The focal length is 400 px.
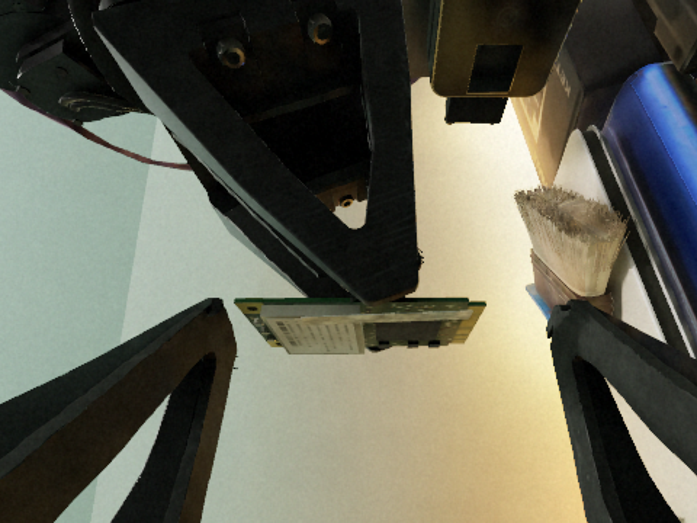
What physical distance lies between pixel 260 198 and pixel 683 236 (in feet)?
0.598

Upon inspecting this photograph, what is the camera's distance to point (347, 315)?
0.078 m

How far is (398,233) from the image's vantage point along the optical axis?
79 millimetres

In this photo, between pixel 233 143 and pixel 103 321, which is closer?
pixel 233 143

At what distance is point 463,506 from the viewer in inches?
12.85

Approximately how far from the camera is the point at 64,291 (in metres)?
0.549

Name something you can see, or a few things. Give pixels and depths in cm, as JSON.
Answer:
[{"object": "blue handled brush", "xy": [575, 262], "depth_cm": 17.8}, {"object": "small green circuit card", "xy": [350, 330], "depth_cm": 8.7}]

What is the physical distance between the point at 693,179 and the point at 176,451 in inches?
8.35

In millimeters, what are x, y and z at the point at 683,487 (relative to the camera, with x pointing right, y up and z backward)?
(145, -98, -159)

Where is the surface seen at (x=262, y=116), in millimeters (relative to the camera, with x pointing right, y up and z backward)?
(-21, 36, -102)

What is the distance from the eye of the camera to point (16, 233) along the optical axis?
619 millimetres

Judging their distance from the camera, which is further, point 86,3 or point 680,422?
point 86,3

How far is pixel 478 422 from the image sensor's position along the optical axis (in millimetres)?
348

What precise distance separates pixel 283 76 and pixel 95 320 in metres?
0.521

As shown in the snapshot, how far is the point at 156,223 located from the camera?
554 mm

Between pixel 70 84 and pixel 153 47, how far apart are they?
12.4 cm

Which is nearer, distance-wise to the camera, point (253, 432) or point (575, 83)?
point (575, 83)

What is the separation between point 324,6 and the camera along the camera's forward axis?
0.090m
